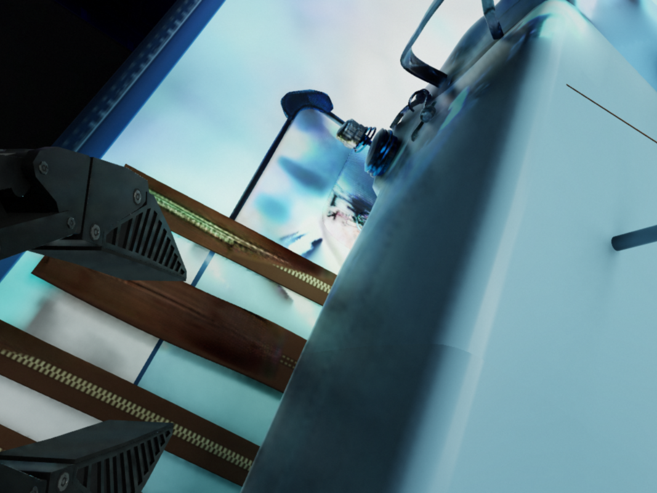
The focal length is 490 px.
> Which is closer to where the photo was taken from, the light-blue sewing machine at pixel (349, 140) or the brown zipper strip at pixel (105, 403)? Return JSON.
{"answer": "light-blue sewing machine"}
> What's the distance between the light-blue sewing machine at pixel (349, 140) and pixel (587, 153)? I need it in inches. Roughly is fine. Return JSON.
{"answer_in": 4}
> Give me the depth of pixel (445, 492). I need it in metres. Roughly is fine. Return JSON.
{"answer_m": 0.10}
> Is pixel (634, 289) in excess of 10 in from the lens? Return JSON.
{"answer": false}
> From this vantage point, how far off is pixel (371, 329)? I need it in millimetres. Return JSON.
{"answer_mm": 141}
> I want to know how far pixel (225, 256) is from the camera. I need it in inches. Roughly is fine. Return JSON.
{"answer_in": 12}
